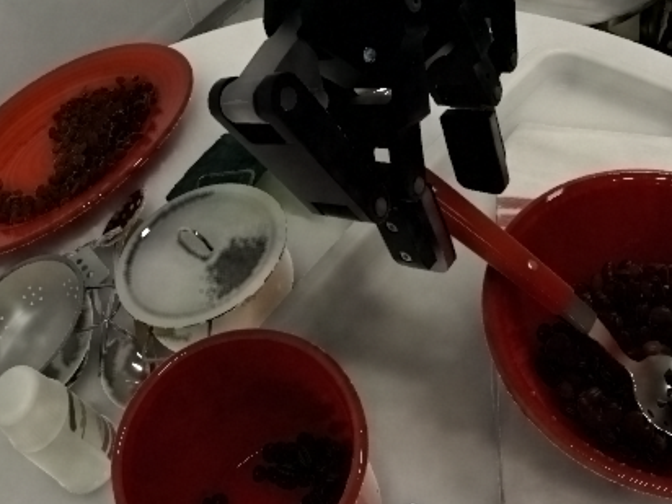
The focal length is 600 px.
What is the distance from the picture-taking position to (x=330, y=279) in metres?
0.302

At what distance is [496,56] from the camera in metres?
0.218

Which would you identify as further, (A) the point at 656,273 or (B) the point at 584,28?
(B) the point at 584,28

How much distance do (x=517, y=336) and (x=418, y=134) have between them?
10.5cm

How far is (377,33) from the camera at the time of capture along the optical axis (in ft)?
0.538

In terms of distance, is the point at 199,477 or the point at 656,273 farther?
the point at 656,273

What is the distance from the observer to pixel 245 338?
21.4 centimetres

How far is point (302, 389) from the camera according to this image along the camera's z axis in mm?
231

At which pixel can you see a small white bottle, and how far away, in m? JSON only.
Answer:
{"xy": [20, 410], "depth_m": 0.236}

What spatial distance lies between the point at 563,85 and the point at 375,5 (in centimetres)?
29.6

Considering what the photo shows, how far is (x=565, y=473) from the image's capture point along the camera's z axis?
22.8 cm

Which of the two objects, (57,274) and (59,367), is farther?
(57,274)

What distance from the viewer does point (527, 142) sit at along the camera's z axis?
370mm

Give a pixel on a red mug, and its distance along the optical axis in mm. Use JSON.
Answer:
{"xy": [214, 387], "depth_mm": 230}

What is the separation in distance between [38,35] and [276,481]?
69.3 centimetres

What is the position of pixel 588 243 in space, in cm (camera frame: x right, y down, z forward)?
(12.1, -0.6, 27.6)

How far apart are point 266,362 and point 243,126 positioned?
98mm

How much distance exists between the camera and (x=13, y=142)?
1.724 ft

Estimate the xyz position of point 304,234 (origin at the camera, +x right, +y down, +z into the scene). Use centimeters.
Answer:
(-1.9, -1.1, 36.3)

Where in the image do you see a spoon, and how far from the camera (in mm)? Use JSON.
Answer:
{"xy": [457, 214], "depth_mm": 232}
